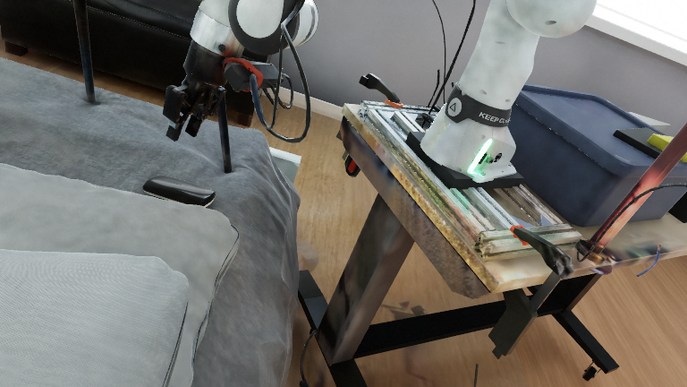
Need depth of the spot at pixel (x=292, y=313) from the camera. Report lengths in centimeters. Number only.
=> 111.6
Need depth of the spot at pixel (x=426, y=374) from the camera. Report lengths in centimeters. Number only.
=> 150.1
Need depth of the spot at pixel (x=52, y=198) from the camera. Report lengths in centimeters. Number only.
=> 63.1
Need depth of the spot at pixel (x=415, y=124) from the camera. Report lengths in centimeters. Number only.
=> 107.0
